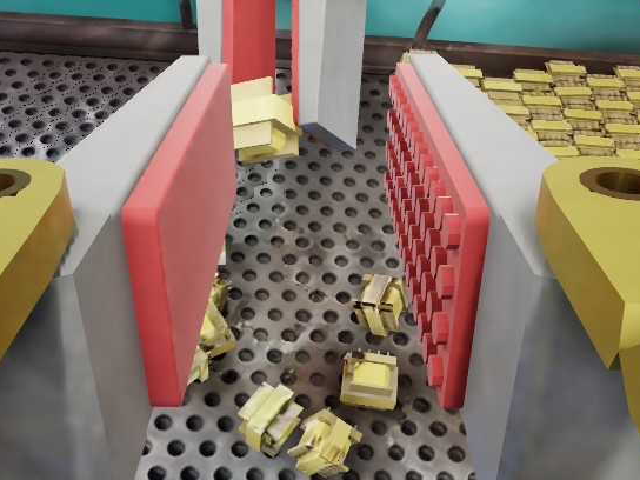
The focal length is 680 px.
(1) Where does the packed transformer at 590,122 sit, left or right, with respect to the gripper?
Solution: right
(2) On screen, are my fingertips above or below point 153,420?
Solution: Above
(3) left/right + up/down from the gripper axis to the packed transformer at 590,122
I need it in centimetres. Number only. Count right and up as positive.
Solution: (12.5, -5.8)
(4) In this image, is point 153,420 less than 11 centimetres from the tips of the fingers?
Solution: No
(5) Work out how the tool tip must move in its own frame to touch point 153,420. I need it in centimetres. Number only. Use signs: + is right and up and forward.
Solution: (-5.0, -11.4, 6.1)
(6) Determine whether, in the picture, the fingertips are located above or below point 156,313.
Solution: Above
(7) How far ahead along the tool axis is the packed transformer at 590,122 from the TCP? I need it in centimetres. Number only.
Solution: 19.8
